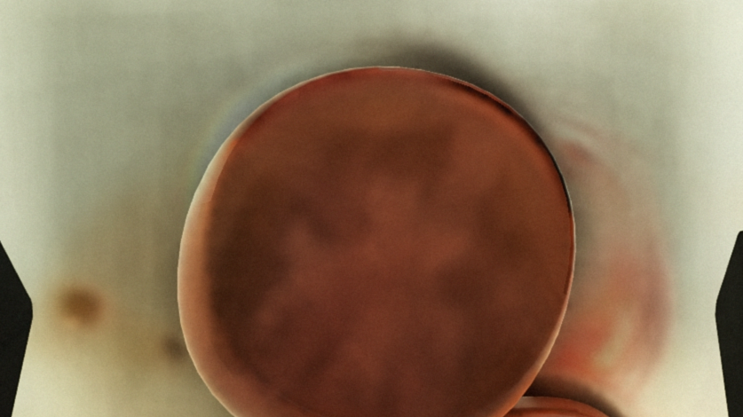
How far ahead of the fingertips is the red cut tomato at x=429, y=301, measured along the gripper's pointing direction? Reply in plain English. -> Approximately 2.1cm.
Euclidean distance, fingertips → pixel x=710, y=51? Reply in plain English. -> 9.8cm, roughly.
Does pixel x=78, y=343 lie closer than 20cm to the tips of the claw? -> Yes
